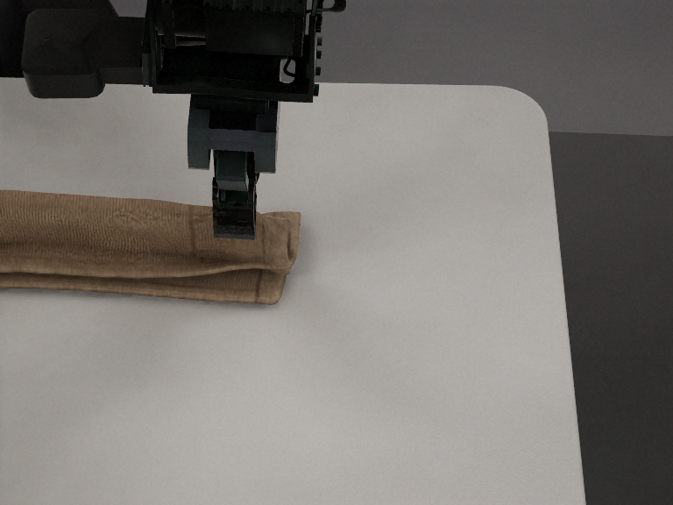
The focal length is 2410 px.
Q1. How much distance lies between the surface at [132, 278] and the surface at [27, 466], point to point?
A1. about 0.6 feet

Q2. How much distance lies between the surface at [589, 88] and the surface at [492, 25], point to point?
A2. about 0.5 feet

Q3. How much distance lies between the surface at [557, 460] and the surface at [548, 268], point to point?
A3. about 0.6 feet

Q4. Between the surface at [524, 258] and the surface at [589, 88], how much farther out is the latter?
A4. about 4.1 feet

